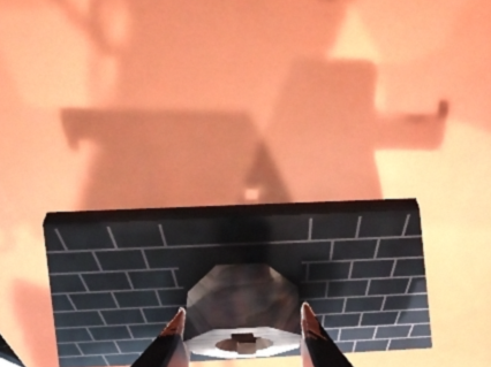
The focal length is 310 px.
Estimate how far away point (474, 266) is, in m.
0.18
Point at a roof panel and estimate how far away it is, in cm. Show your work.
Location: (212, 276)
Edge pixels: (50, 291), (425, 269)
Apparent size = sqrt((425 - 50)^2 + (291 - 269)^2) = 376 px
Physical size: about 12.0 cm
Depth = focal length * physical size / apparent size = 310 * 12.0 / 376 = 9.9 cm
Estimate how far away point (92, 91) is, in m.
0.15
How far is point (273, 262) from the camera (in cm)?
9.6
